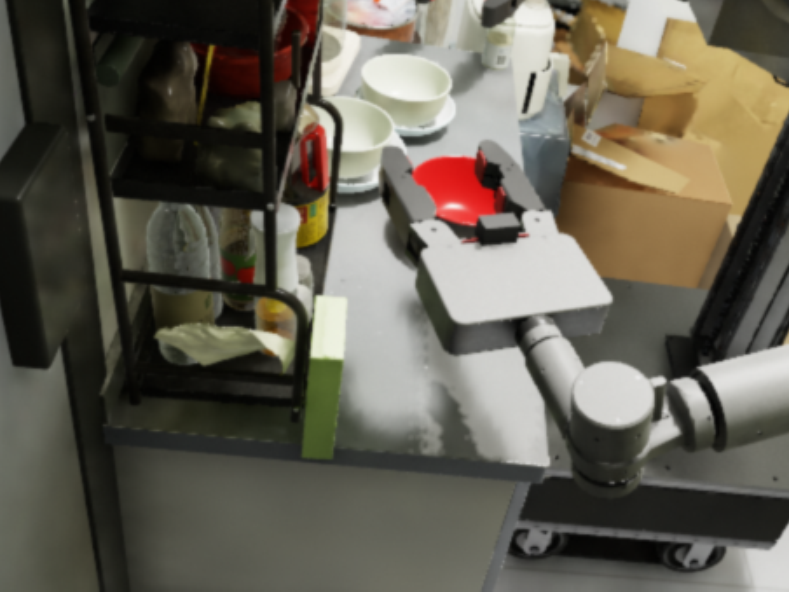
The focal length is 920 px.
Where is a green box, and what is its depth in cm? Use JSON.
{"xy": [320, 376], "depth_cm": 92.2}
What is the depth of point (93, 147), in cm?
79.8
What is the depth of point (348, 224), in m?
1.328
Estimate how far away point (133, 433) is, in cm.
100.3
